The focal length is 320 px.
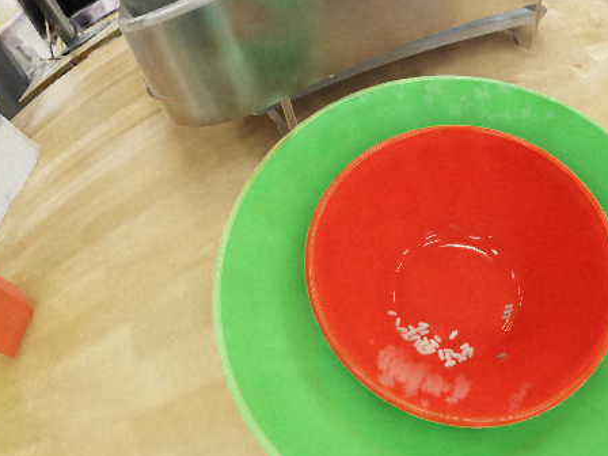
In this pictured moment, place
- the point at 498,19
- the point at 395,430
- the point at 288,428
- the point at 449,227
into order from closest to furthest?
the point at 288,428 → the point at 395,430 → the point at 449,227 → the point at 498,19

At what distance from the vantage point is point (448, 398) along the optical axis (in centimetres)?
7.9

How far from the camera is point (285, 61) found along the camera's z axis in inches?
5.46

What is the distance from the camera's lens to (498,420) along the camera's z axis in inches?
2.38

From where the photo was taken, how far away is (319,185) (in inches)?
5.05

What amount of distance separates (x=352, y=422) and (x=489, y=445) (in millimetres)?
49

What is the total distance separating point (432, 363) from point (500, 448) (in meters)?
0.044

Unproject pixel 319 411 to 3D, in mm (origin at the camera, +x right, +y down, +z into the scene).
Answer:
(4, 54, 84)

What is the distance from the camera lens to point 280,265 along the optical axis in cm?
11.3

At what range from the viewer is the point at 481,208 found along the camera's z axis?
132mm

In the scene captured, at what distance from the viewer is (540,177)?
104mm

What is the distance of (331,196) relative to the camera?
11.4 centimetres

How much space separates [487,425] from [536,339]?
5.4cm

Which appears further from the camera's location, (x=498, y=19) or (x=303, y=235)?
(x=498, y=19)

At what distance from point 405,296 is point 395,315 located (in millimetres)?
10

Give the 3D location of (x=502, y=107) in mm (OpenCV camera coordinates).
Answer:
(83, -51, 113)
